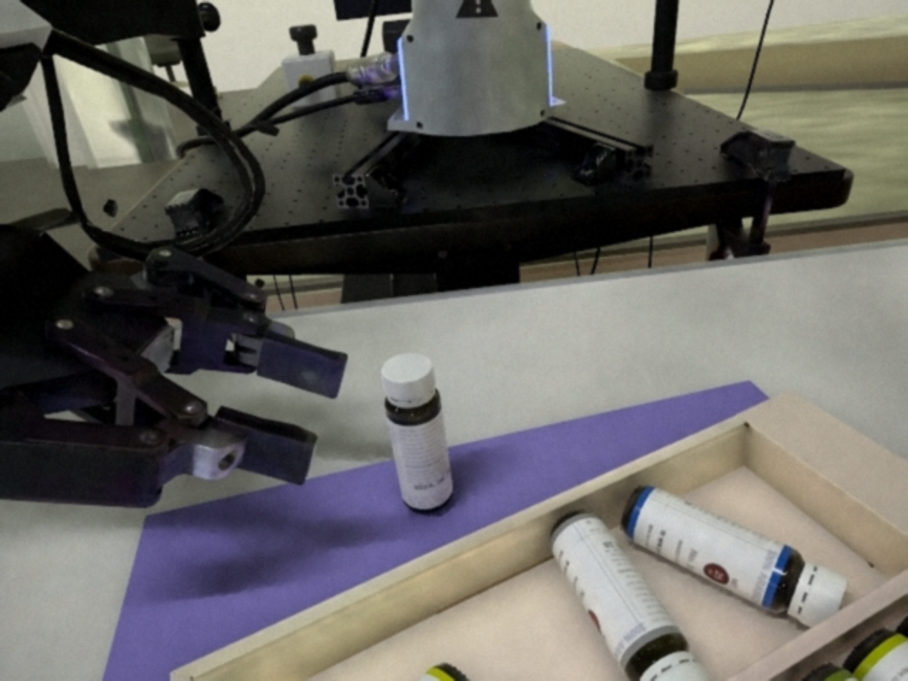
Prompt: How far off is the white bottle at (676, 534) from whoever took this picture (cm)? Just the number.
Response: 23.8

Prompt: What does the white bottle at (676, 534) measure across (cm)? Just the number.
Response: 2.4

